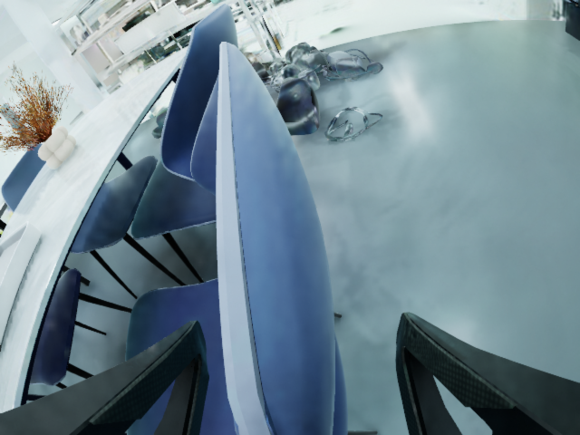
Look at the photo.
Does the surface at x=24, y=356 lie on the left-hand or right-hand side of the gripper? Left for the surface at x=24, y=356.
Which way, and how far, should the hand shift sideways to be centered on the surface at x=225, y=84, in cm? Best guess: 3.2 cm to the left.
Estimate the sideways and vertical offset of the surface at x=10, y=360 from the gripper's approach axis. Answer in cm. Go 36.1 cm to the left and 17.3 cm down.
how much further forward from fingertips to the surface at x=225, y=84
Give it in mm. The surface at x=225, y=84 is 57 mm ahead.
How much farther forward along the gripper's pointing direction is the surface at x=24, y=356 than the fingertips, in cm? The surface at x=24, y=356: 5.7 cm.
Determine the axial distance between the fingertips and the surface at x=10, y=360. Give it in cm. The surface at x=10, y=360 is 5.6 cm ahead.
